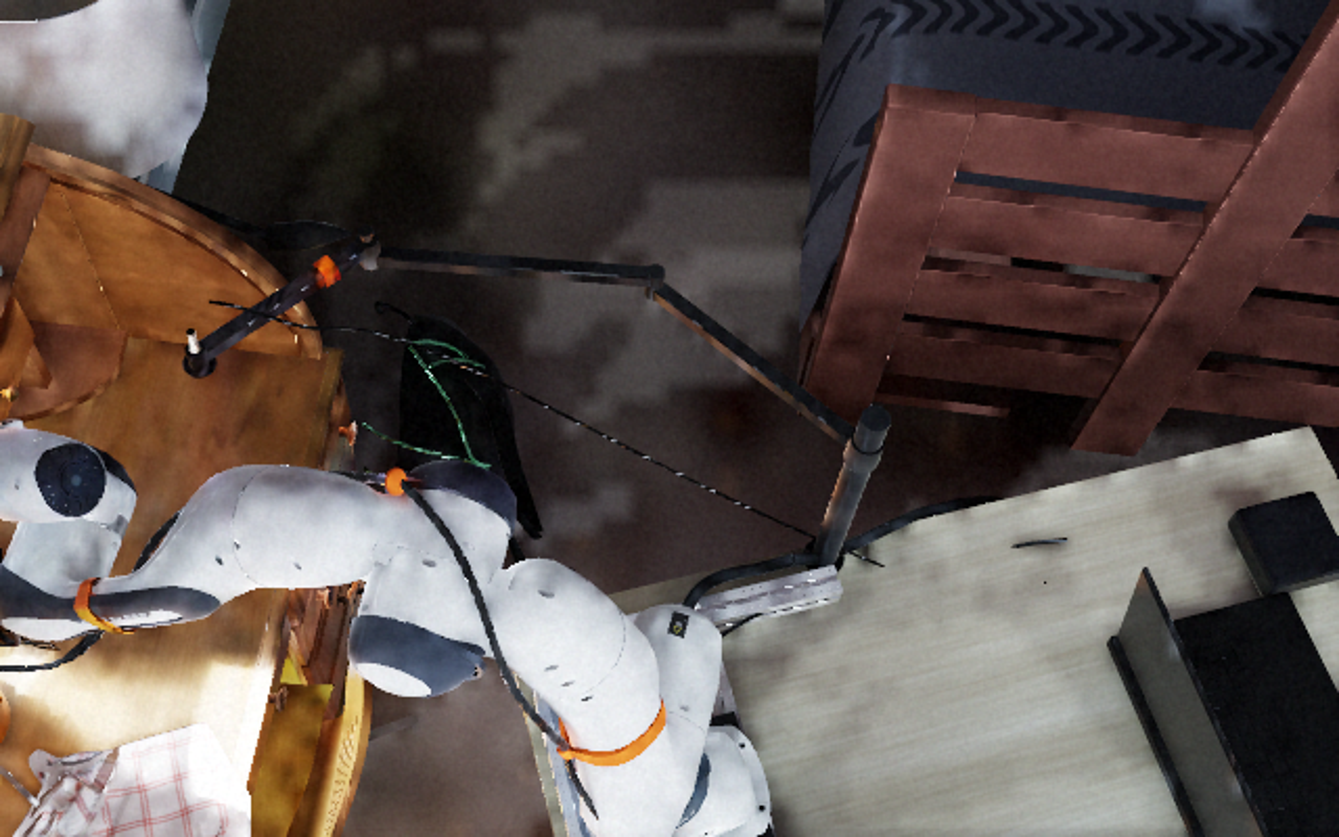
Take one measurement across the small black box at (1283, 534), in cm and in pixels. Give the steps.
True span: about 12.4 cm
Opposite edges: (1275, 500), (1297, 589)
Apparent span = sqrt((1297 - 1275)^2 + (589 - 500)^2) = 92 px
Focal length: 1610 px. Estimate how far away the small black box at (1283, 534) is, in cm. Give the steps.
Depth = focal length * true span / apparent span = 1610 * 12.4 / 92 = 217.0 cm
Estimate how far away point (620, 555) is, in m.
2.91
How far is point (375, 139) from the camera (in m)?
3.31
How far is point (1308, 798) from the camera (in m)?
2.00
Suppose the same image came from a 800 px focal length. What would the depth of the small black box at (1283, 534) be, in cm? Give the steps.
Depth = focal length * true span / apparent span = 800 * 12.4 / 92 = 107.8 cm
